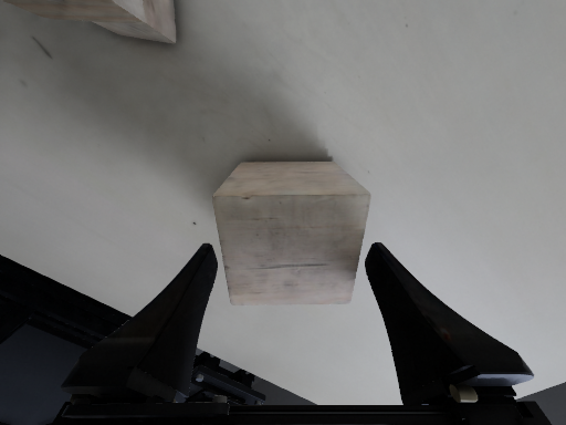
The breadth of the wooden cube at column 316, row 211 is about 7.9 cm.
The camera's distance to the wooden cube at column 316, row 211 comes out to 10.2 cm.
